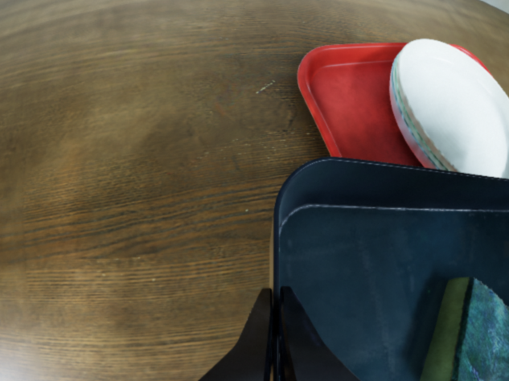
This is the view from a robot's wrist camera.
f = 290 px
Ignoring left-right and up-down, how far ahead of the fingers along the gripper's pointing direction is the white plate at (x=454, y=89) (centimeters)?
21.6 centimeters.
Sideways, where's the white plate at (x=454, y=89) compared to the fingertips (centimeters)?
20.2 centimeters to the right.
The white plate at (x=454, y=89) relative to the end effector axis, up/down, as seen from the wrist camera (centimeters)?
6.5 centimeters up.
